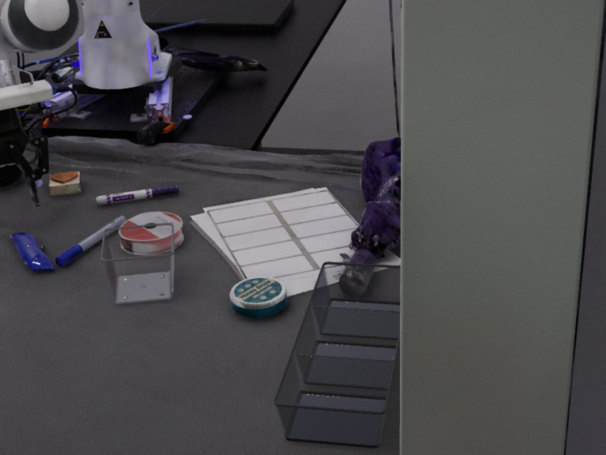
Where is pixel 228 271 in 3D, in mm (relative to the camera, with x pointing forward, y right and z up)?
(1558, -109, -64)

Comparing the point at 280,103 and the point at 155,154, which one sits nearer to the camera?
the point at 155,154

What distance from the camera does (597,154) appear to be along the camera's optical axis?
2.228ft

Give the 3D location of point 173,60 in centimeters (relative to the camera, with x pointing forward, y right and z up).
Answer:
(224.2, -27.3, 35.1)

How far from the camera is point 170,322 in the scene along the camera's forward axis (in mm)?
1437

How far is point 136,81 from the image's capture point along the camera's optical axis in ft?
6.890

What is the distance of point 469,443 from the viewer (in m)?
0.786

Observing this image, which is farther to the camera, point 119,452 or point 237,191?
point 237,191

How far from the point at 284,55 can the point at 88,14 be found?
22.04 inches

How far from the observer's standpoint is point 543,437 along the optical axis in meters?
0.770

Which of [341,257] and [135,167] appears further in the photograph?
[135,167]

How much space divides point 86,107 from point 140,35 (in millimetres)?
198

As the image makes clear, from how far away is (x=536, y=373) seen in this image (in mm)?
748

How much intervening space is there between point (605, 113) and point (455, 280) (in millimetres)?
150

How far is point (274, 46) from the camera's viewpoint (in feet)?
8.346

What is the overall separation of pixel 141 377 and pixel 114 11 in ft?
3.109

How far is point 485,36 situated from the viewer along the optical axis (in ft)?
2.129
